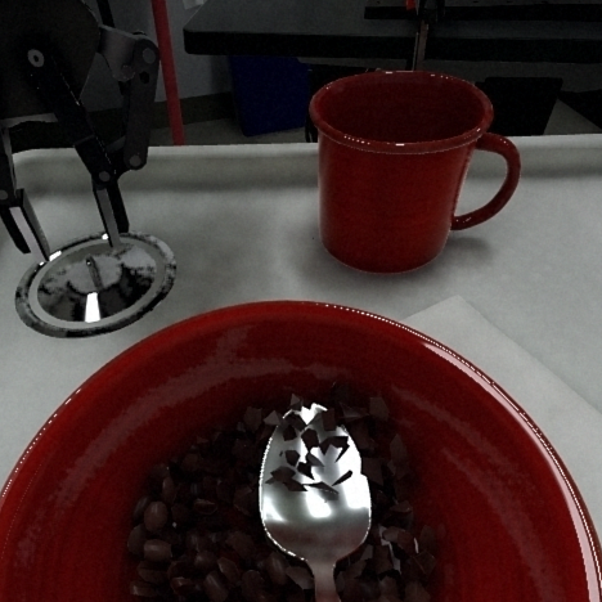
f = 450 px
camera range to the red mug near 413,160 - 210 millimeters
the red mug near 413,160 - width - 106 millimeters
